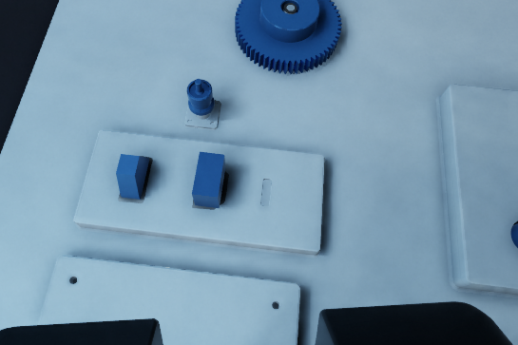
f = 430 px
The physical length of the blue rectangular block at pixel (204, 173) comes to roughly 1 inch.
The estimated depth of the blue upright block at pixel (133, 178) from the camera is 8 inches.
Along the camera's viewing axis, the blue rectangular block at pixel (204, 173) is 8 inches out.
